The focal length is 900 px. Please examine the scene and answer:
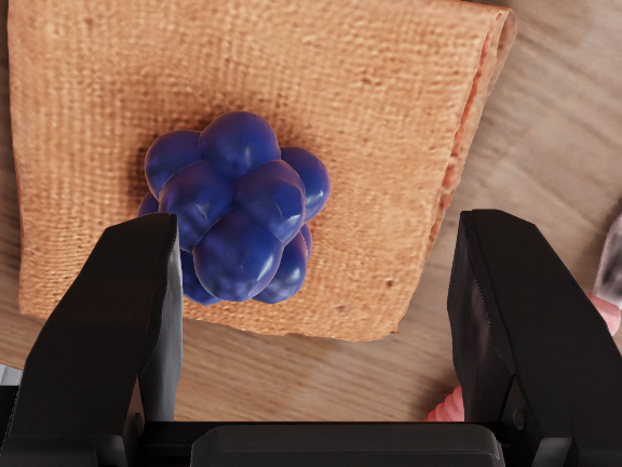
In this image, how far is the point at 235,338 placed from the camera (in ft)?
0.868

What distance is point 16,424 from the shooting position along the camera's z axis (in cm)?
11.0

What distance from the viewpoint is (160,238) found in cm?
14.2

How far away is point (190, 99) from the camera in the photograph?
20.5cm

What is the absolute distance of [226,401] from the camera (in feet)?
0.926

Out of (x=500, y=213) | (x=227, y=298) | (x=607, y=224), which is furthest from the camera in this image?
(x=607, y=224)

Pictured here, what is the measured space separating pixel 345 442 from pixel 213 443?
0.012 m

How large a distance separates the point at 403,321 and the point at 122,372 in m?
0.154

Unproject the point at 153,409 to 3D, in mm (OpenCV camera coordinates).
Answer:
(-22, 25, 127)

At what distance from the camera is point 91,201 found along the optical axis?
0.216 metres

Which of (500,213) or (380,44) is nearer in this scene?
(500,213)

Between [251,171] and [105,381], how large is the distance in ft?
0.290

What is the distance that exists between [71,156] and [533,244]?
114 millimetres

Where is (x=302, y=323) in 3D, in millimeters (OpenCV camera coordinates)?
(-2, 25, 251)

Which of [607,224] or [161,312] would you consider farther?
[607,224]

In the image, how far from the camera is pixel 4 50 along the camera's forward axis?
0.666 ft

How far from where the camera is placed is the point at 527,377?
0.118 m

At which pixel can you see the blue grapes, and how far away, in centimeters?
(234, 248), 18.9 centimeters
